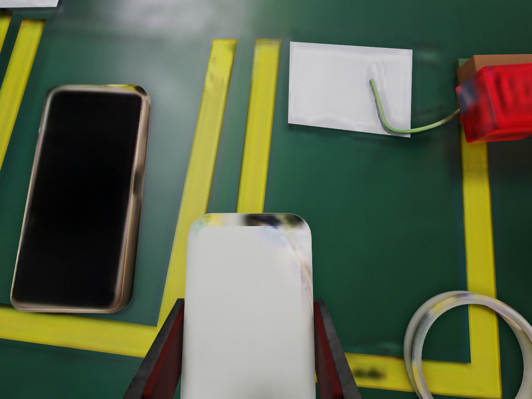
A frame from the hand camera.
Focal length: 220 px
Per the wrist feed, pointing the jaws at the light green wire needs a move up.
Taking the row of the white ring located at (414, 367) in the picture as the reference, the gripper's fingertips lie above it.
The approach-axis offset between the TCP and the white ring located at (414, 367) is 1.1 cm.
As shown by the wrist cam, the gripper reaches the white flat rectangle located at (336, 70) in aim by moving up.
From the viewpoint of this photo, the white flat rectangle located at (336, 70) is 19.3 cm away.
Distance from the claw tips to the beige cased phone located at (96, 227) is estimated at 13.3 cm.
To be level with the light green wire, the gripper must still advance 9.7 cm.
